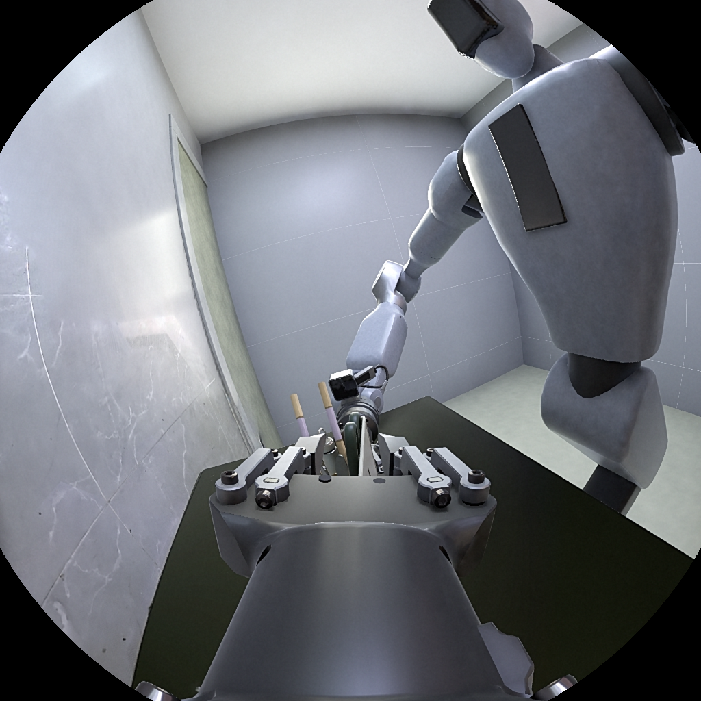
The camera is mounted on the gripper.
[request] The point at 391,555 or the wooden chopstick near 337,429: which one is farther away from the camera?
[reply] the wooden chopstick near 337,429
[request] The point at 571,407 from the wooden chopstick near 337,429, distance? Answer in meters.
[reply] approx. 0.323 m
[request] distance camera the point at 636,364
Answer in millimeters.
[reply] approx. 220 mm
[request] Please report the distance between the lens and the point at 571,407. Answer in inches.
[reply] approx. 11.6 in
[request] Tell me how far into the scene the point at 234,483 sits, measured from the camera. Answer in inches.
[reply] approx. 2.9 in
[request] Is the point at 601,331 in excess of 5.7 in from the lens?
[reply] yes
